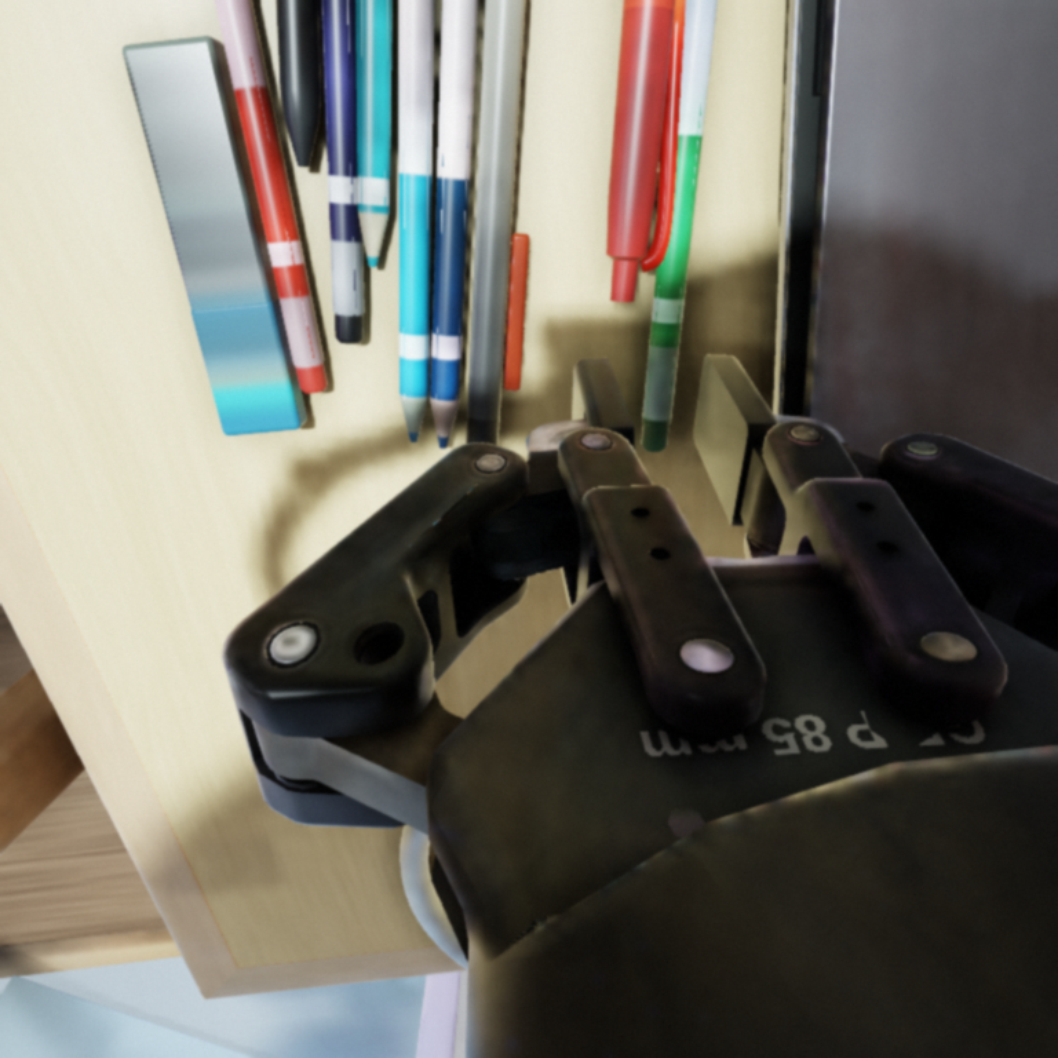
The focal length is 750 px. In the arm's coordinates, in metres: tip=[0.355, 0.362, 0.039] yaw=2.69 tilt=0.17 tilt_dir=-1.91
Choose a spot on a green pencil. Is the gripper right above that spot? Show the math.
Green pencil: at (655, 387)
Going straight down, the gripper lands at: (641, 380)
Offset right in the image: about 0.002 m
Offset up in the image: about 0.000 m
Image right, in the arm's axes = (cos(yaw), sin(yaw)) = (cos(2.69), sin(2.69)) = (-0.900, 0.436)
Image up, in the arm's axes = (-sin(yaw), cos(yaw)) = (-0.436, -0.900)
Move = offset right * image right + offset up * image up = 0.002 * (-0.900, 0.436) + 0.000 * (-0.436, -0.900) = (-0.002, 0.001) m
Goal = tip + move = (0.355, 0.362) + (-0.002, 0.001) = (0.353, 0.363) m
Distance to move = sqrt((-0.002)^2 + 0.001^2) = 0.002 m
Lined up (within 0.02 m)? 0.002 < 0.02, so yes
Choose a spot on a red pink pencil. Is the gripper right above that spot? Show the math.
Red pink pencil: at (250, 57)
Going straight down, the gripper lands at: (641, 380)
Offset right in the image: about -0.084 m
Offset up in the image: about 0.067 m
Image right, in the arm's axes = (cos(yaw), sin(yaw)) = (cos(2.69), sin(2.69)) = (-0.900, 0.436)
Image up, in the arm's axes = (-sin(yaw), cos(yaw)) = (-0.436, -0.900)
Move = offset right * image right + offset up * image up = -0.084 * (-0.900, 0.436) + 0.067 * (-0.436, -0.900) = (0.046, -0.097) m
Goal = tip + move = (0.355, 0.362) + (0.046, -0.097) = (0.401, 0.265) m
Distance to move = sqrt(0.046^2 + (-0.097)^2) = 0.107 m
Lined up (within 0.02 m)? 0.107 >= 0.02, so no
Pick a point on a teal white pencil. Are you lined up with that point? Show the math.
Teal white pencil: at (374, 152)
Going straight down, the gripper lands at: (641, 380)
Offset right in the image: about -0.061 m
Offset up in the image: about 0.049 m
Image right, in the arm's axes = (cos(yaw), sin(yaw)) = (cos(2.69), sin(2.69)) = (-0.900, 0.436)
Image up, in the arm's axes = (-sin(yaw), cos(yaw)) = (-0.436, -0.900)
Move = offset right * image right + offset up * image up = -0.061 * (-0.900, 0.436) + 0.049 * (-0.436, -0.900) = (0.034, -0.071) m
Goal = tip + move = (0.355, 0.362) + (0.034, -0.071) = (0.389, 0.291) m
Distance to move = sqrt(0.034^2 + (-0.071)^2) = 0.079 m
Lined up (within 0.02 m)? 0.079 >= 0.02, so no
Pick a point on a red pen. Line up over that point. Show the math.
Red pen: at (659, 21)
Going straight down, the gripper lands at: (641, 380)
Offset right in the image: about -0.003 m
Offset up in the image: about 0.072 m
Image right, in the arm's axes = (cos(yaw), sin(yaw)) = (cos(2.69), sin(2.69)) = (-0.900, 0.436)
Image up, in the arm's axes = (-sin(yaw), cos(yaw)) = (-0.436, -0.900)
Move = offset right * image right + offset up * image up = -0.003 * (-0.900, 0.436) + 0.072 * (-0.436, -0.900) = (-0.029, -0.066) m
Goal = tip + move = (0.355, 0.362) + (-0.029, -0.066) = (0.326, 0.296) m
Distance to move = sqrt((-0.029)^2 + (-0.066)^2) = 0.072 m
Lined up before the move (within 0.02 m)? 0.072 >= 0.02, so no
